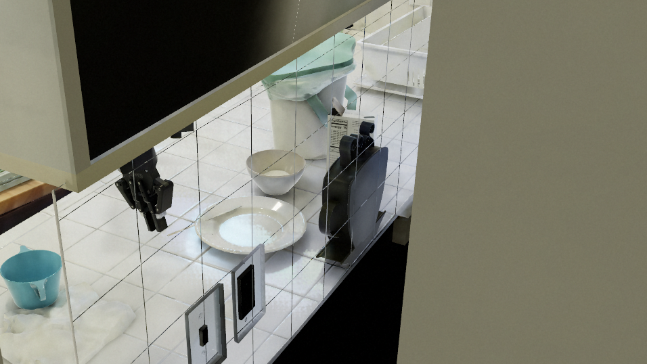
Question: Say the depth of the point at x=109, y=344.
A. 59 cm B. 264 cm C. 125 cm D. 28 cm
Answer: C. 125 cm

Question: Which has the larger depth value, the point at x=266, y=193 or the point at x=128, y=337?
A. the point at x=128, y=337 B. the point at x=266, y=193
Answer: B. the point at x=266, y=193

Question: how far away is the point at x=177, y=298 from the camera in this shot
A. 136 cm B. 318 cm C. 89 cm D. 208 cm
Answer: A. 136 cm

Question: Looking at this photo, what's the depth of the point at x=316, y=109?
A. 173 cm B. 557 cm C. 310 cm D. 999 cm
Answer: A. 173 cm

